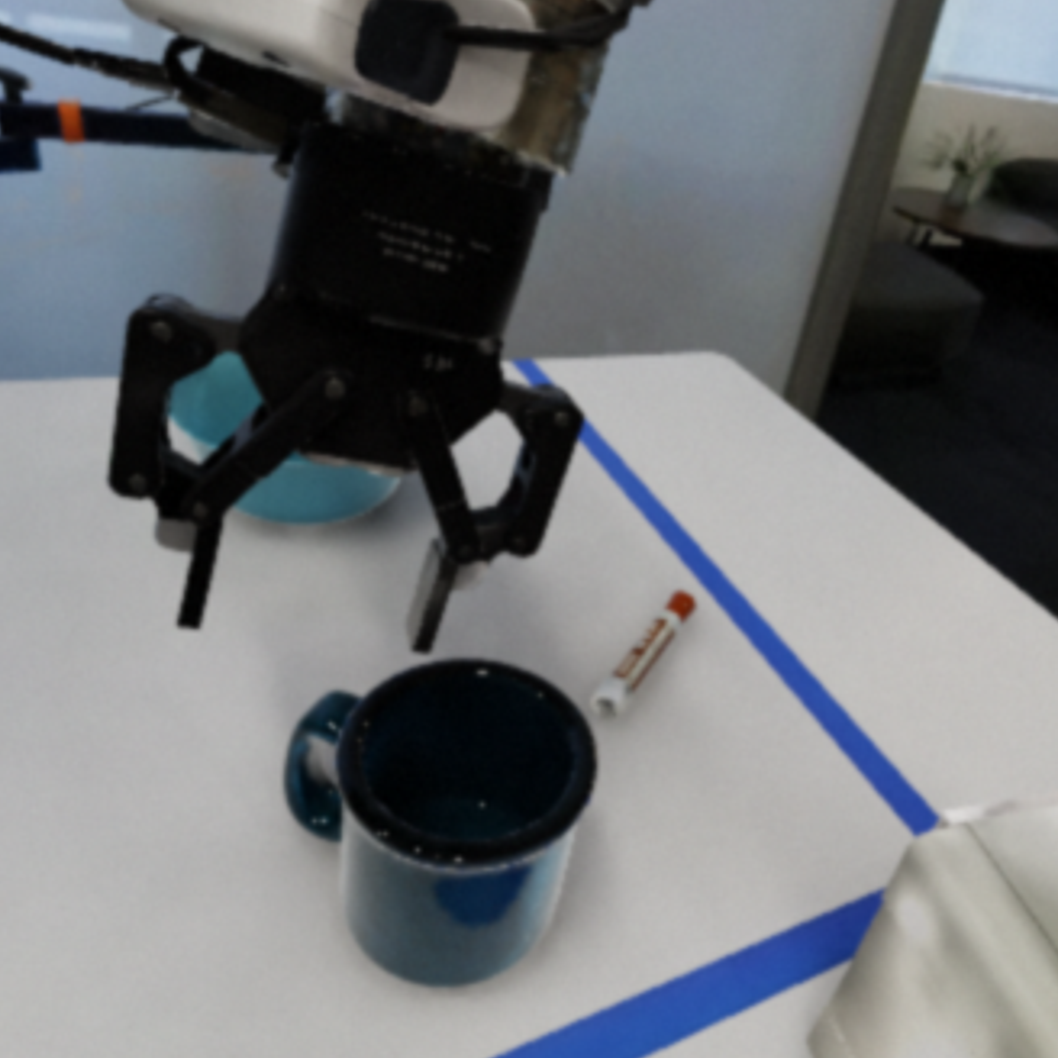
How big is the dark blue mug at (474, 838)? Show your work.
Physical size ~ 12.7 cm
Edges: (393, 677), (530, 950)
Apparent size = sqrt((530 - 393)**2 + (950 - 677)**2) = 305 px
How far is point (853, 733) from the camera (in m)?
0.542
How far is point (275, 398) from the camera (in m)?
0.279
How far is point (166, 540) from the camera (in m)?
0.285
